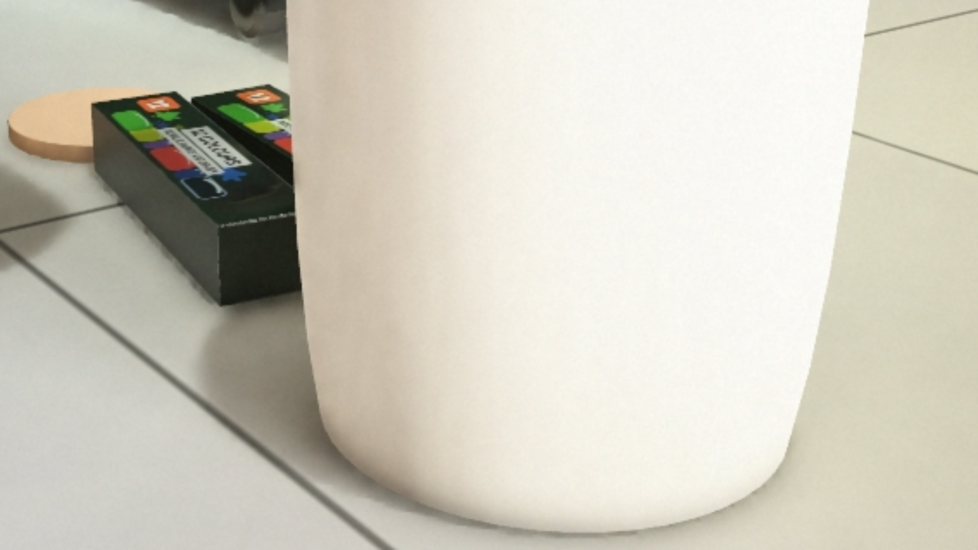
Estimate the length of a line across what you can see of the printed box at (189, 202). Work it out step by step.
Physical size ≈ 5.2 cm
Opposite edges: (154, 235), (248, 150)
Size in the image = √((248 - 154)² + (235 - 150)²) = 127 px
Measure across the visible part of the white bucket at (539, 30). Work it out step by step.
Physical size ≈ 15.9 cm
Opposite edges: (289, 104), (855, 104)
Size in the image = 855 - 289 = 566 px
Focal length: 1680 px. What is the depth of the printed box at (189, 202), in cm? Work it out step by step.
Depth = focal length · physical size / size in the image = 1680 · 5.2 / 127 = 68.8 cm
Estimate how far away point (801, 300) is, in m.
0.481
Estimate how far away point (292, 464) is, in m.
0.518
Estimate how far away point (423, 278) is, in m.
0.464
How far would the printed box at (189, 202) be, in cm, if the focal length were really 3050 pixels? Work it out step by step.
Depth = focal length · physical size / size in the image = 3050 · 5.2 / 127 = 124.9 cm
